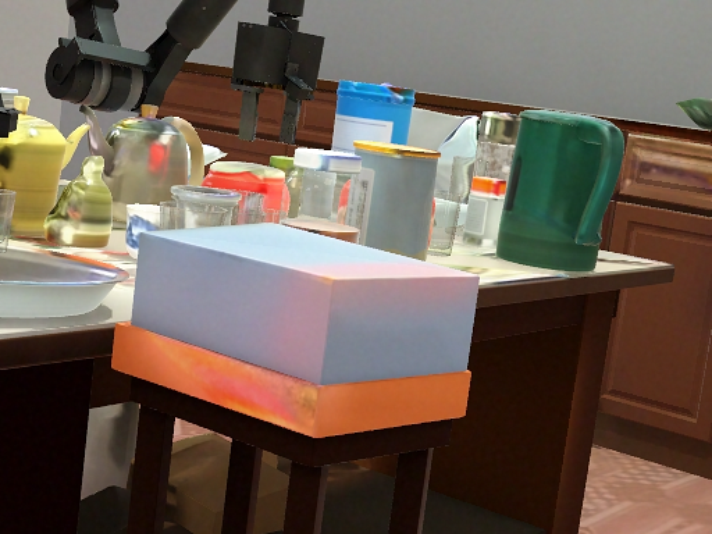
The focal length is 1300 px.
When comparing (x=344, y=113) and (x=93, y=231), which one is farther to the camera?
(x=344, y=113)

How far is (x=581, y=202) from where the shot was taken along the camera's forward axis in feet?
5.94

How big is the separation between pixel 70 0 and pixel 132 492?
97.0cm

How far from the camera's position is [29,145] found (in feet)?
4.90

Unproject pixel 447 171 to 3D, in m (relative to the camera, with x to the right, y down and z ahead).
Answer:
(0.155, -0.162, 2.207)

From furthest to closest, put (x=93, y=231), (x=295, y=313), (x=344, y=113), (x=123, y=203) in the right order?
1. (x=344, y=113)
2. (x=123, y=203)
3. (x=93, y=231)
4. (x=295, y=313)

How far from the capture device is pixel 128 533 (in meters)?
1.08

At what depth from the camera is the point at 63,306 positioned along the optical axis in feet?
3.58

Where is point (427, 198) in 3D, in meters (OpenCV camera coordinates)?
(0.084, -0.080, 1.513)

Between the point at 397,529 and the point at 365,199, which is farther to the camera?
the point at 365,199

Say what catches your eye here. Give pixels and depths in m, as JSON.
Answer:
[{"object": "blue-grey box", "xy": [262, 310], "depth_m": 0.965}, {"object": "green pitcher", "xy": [576, 167], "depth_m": 1.801}, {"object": "oval metal tray", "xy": [20, 294], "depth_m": 1.057}, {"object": "steel kettle", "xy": [153, 127], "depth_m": 1.763}, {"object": "olive-green ornament", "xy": [85, 216], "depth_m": 1.474}]

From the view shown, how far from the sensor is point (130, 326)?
1050 millimetres

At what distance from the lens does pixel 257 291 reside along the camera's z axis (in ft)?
3.17

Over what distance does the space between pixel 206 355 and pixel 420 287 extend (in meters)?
0.17

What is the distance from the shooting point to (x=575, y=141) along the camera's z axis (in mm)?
1797

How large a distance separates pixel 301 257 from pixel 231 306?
0.216ft

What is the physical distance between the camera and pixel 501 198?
6.472 ft

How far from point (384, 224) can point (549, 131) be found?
1.357 feet
